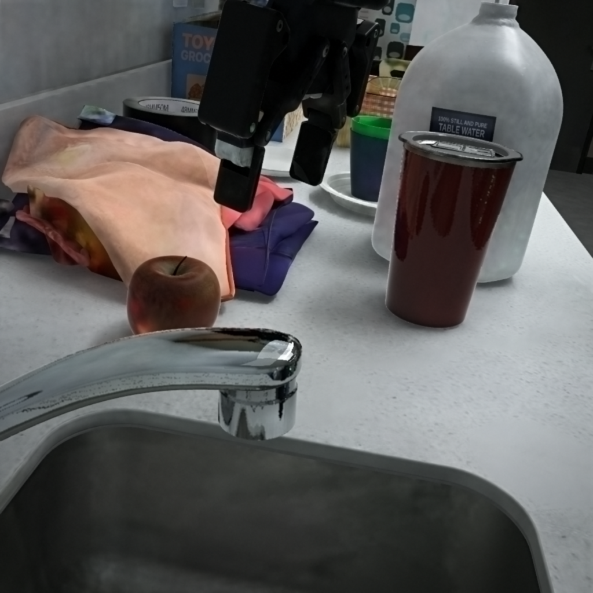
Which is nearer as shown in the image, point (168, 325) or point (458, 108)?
point (168, 325)

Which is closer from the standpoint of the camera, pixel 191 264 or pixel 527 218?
pixel 191 264

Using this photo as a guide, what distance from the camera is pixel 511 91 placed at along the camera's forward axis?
1.913 feet

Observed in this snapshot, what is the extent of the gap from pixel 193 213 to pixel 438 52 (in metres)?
0.261

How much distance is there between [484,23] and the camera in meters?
0.613

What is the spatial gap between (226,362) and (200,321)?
28.7 centimetres

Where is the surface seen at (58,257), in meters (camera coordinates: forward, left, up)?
(0.564, 0.196, 0.032)

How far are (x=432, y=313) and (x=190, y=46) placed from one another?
745 mm

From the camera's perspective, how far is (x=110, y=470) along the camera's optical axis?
0.440 metres

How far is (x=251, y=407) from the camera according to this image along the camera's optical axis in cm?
18.7

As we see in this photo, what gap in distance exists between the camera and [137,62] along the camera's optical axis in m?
1.012

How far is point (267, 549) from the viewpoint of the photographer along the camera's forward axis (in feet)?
1.473

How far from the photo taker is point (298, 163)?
44.7 centimetres

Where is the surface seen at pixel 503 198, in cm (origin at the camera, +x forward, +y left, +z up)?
(52.6, -15.9, 7.5)

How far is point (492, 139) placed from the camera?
59.5cm

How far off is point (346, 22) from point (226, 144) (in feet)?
0.344

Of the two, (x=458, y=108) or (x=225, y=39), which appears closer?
(x=225, y=39)
